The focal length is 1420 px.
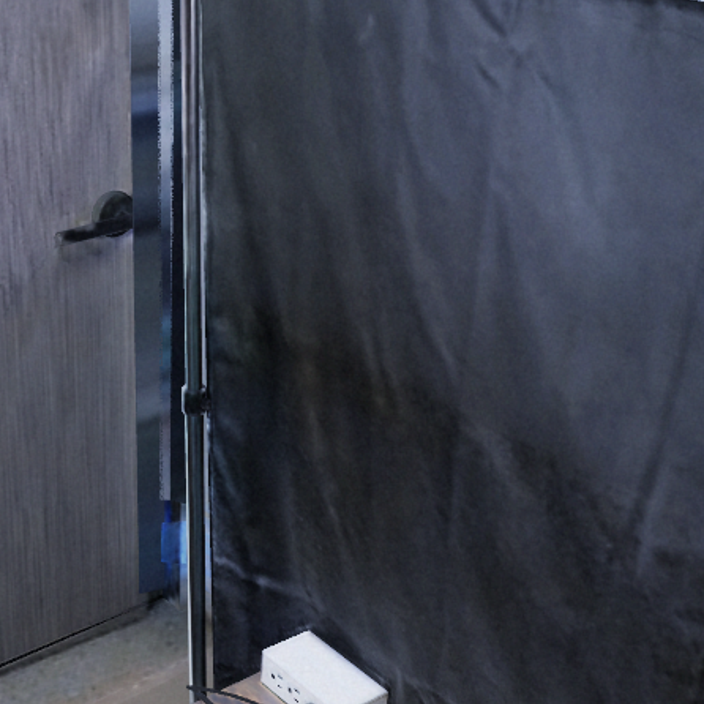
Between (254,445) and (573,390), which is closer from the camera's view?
(573,390)

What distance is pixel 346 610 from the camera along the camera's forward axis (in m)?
1.580

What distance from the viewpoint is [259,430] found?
1590 millimetres

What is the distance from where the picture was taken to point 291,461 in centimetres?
157.0

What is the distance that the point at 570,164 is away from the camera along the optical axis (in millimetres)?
1177

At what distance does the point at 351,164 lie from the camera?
1.360 meters

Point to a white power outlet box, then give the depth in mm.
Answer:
(335,693), 1535 mm

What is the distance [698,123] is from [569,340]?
234mm

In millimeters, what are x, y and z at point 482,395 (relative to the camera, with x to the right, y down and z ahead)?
(121, 40, 1314)

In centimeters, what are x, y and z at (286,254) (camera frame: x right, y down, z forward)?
(-6.8, -10.0, 146.5)

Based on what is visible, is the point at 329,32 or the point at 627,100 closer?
the point at 627,100

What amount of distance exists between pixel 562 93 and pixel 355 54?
23.7cm

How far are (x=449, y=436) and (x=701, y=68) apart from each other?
0.446 m

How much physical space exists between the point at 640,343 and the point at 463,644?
40.7 centimetres

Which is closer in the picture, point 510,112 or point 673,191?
point 673,191

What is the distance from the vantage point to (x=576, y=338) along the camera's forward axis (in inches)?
48.48

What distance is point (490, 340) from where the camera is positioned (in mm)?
1290

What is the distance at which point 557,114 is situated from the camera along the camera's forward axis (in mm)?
1171
